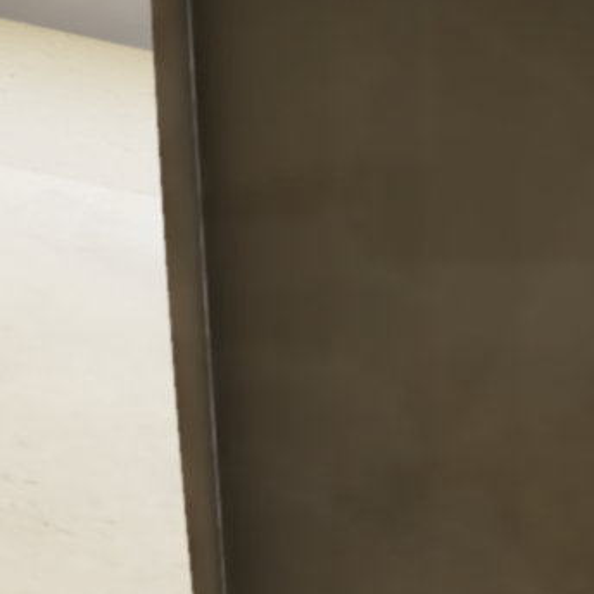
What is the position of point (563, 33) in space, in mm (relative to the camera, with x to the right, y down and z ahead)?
(36, -35, 157)

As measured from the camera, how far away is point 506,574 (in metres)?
0.190

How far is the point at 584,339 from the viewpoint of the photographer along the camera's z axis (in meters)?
0.175

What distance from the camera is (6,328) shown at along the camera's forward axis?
1.056 metres

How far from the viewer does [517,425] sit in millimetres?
180

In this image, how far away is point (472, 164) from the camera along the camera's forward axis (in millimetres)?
164

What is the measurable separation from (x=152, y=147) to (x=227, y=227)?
181.7 cm

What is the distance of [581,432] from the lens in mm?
181

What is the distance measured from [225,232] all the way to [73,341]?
3.005ft

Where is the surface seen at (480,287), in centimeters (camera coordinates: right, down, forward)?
(2.6, -0.1, 17.1)

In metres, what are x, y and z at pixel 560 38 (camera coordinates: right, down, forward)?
(0.036, -0.035, 0.158)

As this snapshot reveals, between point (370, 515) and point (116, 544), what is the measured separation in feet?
1.948

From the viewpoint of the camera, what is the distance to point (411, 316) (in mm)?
173

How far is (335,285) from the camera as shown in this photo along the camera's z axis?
0.170 metres

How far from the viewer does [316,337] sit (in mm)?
173

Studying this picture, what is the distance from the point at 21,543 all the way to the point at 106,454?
14.0cm
